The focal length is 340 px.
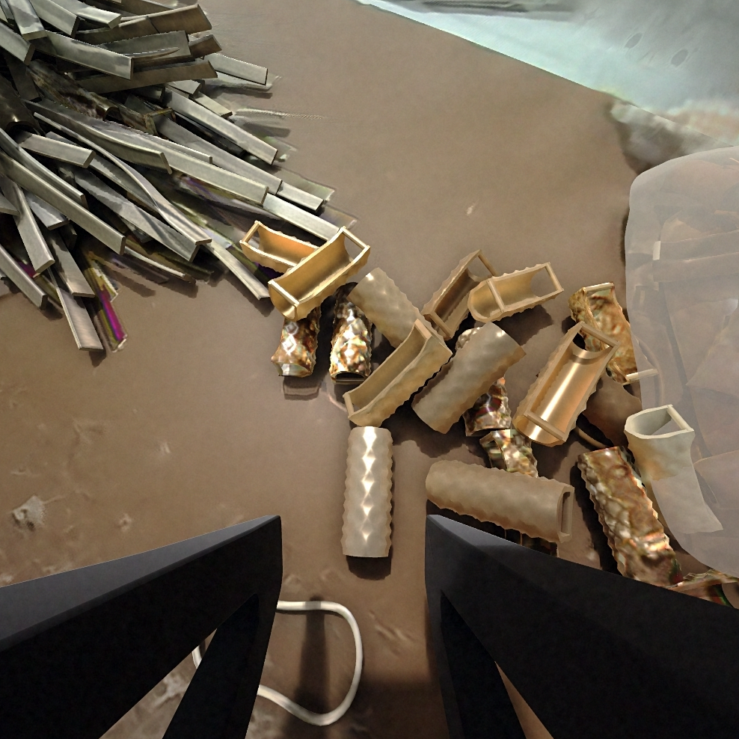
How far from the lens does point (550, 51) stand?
0.698 feet

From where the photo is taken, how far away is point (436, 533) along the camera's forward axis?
57mm

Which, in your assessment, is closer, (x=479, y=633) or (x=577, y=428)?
(x=479, y=633)

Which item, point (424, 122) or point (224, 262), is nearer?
point (224, 262)

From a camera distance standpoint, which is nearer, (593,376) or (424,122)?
(593,376)

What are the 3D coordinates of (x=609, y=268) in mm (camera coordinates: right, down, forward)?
(100, -42, 144)

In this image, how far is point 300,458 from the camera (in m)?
0.113

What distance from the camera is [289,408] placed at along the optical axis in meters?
0.120

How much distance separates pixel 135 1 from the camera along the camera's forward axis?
167mm

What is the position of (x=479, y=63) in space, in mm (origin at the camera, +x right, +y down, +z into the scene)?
(63, -177, 201)

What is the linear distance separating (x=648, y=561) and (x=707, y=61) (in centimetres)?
29.7

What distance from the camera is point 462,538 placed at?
0.145ft

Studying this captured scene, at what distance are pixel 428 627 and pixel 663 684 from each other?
0.098 meters

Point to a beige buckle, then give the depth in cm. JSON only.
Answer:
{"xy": [365, 489], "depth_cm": 9.5}

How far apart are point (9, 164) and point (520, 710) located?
0.239 meters

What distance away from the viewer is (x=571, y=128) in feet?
0.588

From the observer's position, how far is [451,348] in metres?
0.129

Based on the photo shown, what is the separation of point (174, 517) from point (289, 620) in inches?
1.81
